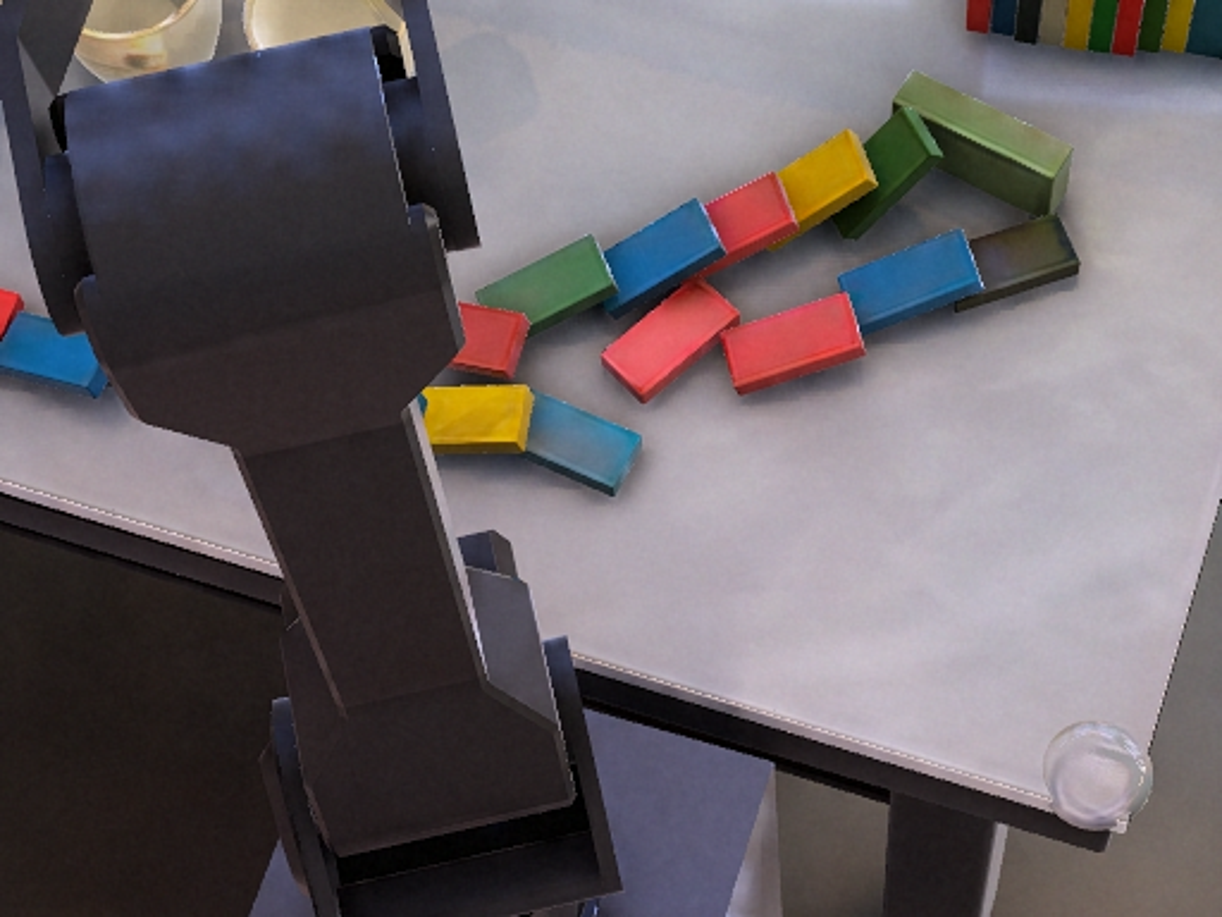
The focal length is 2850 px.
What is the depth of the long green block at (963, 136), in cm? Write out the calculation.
Real span ≈ 6.4 cm
Edges: (892, 102), (1066, 187)
Apparent span = √((1066 − 892)² + (187 − 102)²) = 194 px
Depth = focal length × real span ÷ apparent span = 2850 × 6.4 ÷ 194 = 94.0 cm
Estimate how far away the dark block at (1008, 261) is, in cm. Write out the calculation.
Real span ≈ 2.2 cm
Edges: (999, 231), (1019, 293)
Apparent span = √((1019 − 999)² + (293 − 231)²) = 65 px
Depth = focal length × real span ÷ apparent span = 2850 × 2.2 ÷ 65 = 96.5 cm
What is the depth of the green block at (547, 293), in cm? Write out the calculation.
Real span ≈ 2.3 cm
Edges: (532, 262), (562, 322)
Apparent span = √((562 − 532)² + (322 − 262)²) = 67 px
Depth = focal length × real span ÷ apparent span = 2850 × 2.3 ÷ 67 = 97.8 cm
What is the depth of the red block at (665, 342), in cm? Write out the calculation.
Real span ≈ 4.5 cm
Edges: (619, 382), (721, 296)
Apparent span = √((721 − 619)² + (382 − 296)²) = 133 px
Depth = focal length × real span ÷ apparent span = 2850 × 4.5 ÷ 133 = 96.4 cm
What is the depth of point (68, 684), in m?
1.416
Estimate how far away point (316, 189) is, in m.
0.523
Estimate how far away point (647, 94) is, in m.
0.989
